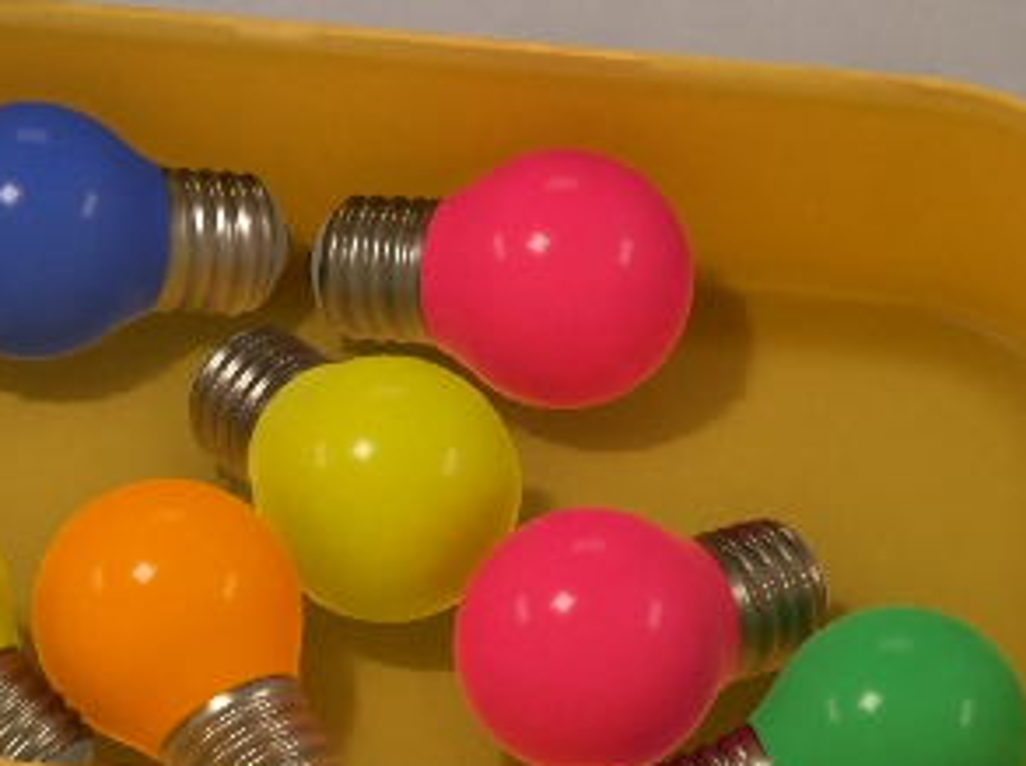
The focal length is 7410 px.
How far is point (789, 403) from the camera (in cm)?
125.0
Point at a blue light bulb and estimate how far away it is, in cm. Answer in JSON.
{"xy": [5, 187], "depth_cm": 122.4}
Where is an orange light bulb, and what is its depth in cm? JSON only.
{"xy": [215, 592], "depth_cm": 117.0}
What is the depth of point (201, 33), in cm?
123.7
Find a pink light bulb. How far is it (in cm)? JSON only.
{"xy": [520, 288], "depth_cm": 121.9}
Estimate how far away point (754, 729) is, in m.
1.17
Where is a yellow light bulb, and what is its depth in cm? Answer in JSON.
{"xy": [341, 442], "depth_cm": 119.0}
